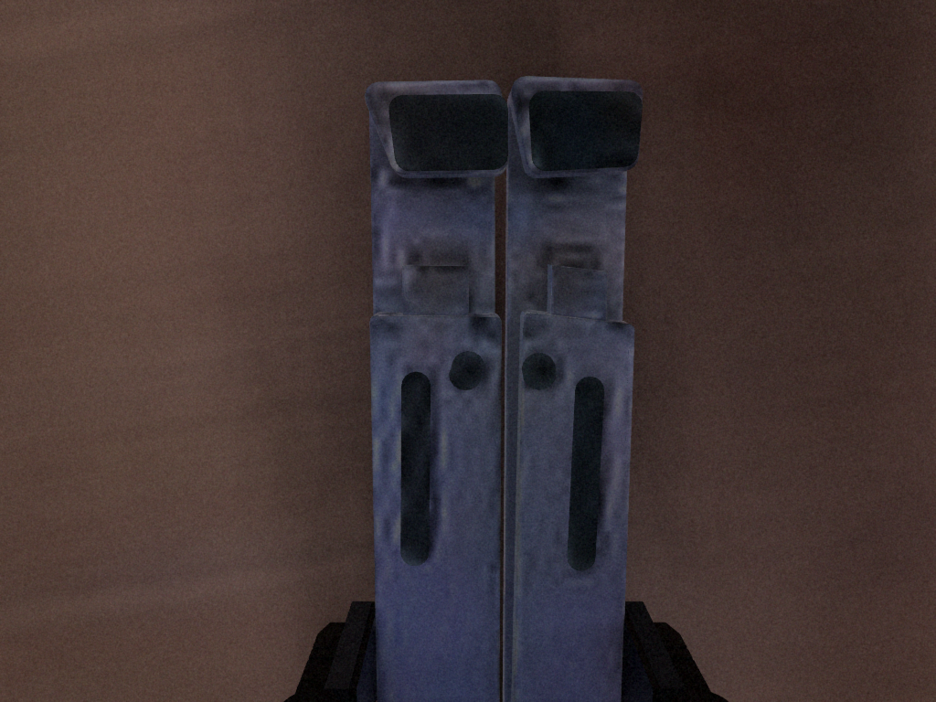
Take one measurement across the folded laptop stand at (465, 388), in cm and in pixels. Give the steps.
Actual size ≈ 5.9 cm
Edges: (371, 388), (632, 388)
Size in the image = 632 − 371 = 261 px
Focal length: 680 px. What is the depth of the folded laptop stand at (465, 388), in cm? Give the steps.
Depth = focal length × actual size / size in the image = 680 × 5.9 / 261 = 15.4 cm
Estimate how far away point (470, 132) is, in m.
0.145
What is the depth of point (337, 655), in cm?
14.9
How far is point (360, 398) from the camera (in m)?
0.226
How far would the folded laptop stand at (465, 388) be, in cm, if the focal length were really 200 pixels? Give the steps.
Depth = focal length × actual size / size in the image = 200 × 5.9 / 261 = 4.5 cm
